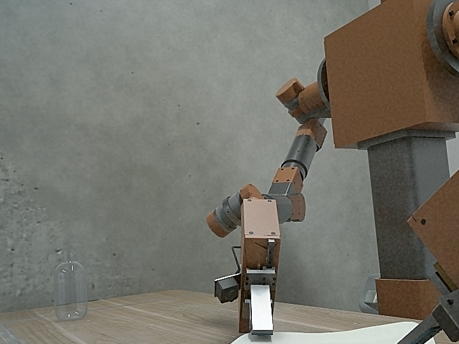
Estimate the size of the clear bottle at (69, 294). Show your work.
Real size ≈ 13.8 cm
Endpoints: (68, 251), (71, 319)
Apparent size = sqrt((71 - 68)^2 + (319 - 251)^2) = 68 px
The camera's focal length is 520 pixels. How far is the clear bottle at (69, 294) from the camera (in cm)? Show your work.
Distance = focal length * real size / apparent size = 520 * 13.8 / 68 = 105.5 cm
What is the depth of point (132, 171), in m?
1.525
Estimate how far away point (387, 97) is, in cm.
103.3
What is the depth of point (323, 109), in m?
1.283
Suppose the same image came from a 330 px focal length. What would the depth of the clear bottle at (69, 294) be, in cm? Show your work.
Distance = focal length * real size / apparent size = 330 * 13.8 / 68 = 67.0 cm
